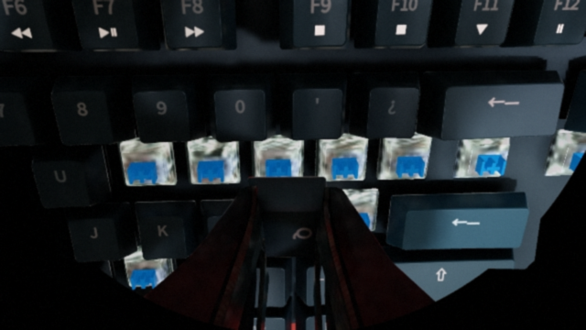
<question>Not the pixel distance, the real one: how far is point (229,70) from point (514,216)?</question>
<answer>Somewhere around 0.094 meters.</answer>
<question>Check the photo: how much farther is point (514,216) than point (238,197)?</question>
<answer>by 0.041 meters</answer>
<question>Find the depth of point (113,63).</question>
<answer>0.133 meters.</answer>
<question>From this vantage point, how far off is point (401,267)?</question>
<answer>The depth is 0.153 meters.</answer>
<question>What's the depth of point (240,54) in this frame?</question>
<answer>0.134 meters, roughly.</answer>
<question>What is the true 3D distance from point (240,54) to point (203,148)?</question>
<answer>Around 0.029 meters.</answer>
